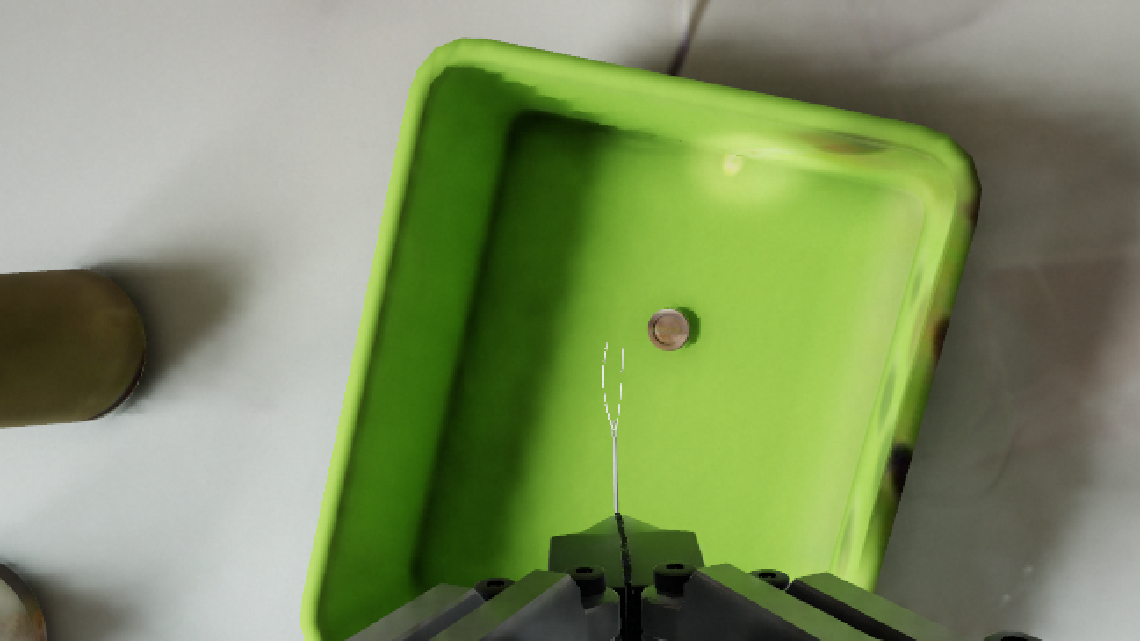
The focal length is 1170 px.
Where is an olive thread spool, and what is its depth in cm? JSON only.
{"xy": [60, 367], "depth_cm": 30.7}
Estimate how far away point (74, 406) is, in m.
0.32
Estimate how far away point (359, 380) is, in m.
0.27
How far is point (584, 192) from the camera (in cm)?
30.3
